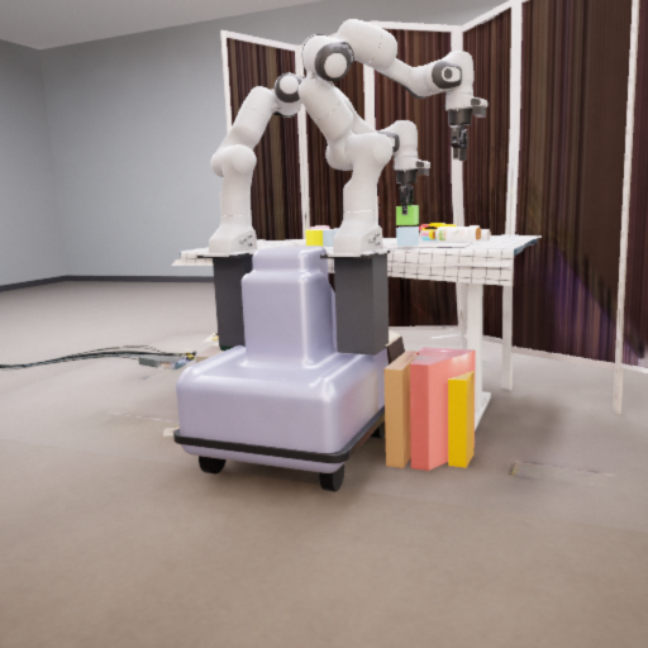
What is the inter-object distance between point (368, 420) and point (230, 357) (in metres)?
0.535

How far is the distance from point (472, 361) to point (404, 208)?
62.2 centimetres

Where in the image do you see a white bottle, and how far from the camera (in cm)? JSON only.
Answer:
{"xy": [462, 232], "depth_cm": 252.2}

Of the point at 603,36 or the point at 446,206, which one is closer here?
the point at 603,36

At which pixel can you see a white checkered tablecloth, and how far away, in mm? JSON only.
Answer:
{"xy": [405, 261], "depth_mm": 2273}

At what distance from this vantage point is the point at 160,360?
3674 mm

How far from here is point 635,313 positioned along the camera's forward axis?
8.146 feet

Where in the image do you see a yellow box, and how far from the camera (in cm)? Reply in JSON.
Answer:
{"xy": [465, 382], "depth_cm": 208.4}

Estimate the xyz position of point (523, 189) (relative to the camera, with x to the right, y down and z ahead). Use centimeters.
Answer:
(89.4, -60.5, 281.4)

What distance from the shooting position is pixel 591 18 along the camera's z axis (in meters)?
2.479

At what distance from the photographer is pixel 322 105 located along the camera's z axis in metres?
1.901

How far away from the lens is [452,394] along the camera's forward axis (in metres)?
2.108

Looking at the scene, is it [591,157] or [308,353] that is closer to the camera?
[308,353]

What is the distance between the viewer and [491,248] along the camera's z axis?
7.127 ft

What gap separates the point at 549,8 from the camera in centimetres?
260.7

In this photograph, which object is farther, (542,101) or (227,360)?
(542,101)

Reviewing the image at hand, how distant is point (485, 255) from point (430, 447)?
0.686 meters

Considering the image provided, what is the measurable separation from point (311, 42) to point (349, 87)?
4.471ft

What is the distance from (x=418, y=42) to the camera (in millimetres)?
3078

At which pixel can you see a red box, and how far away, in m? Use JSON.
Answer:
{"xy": [424, 446], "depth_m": 2.116}

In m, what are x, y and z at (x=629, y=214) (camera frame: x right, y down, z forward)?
(1.196, -0.428, 2.454)
